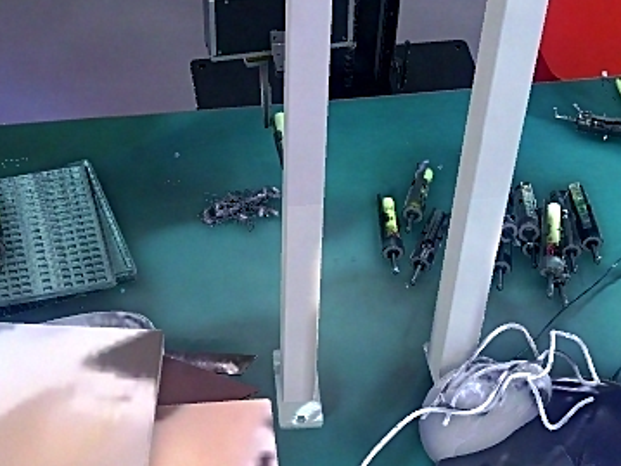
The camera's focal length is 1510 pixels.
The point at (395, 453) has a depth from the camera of 1.58m.
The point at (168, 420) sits 1.50m from the camera.
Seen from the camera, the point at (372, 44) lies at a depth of 2.51m.
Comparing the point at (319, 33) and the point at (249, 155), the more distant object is the point at (249, 155).
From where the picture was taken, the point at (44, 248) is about 1.73m away.
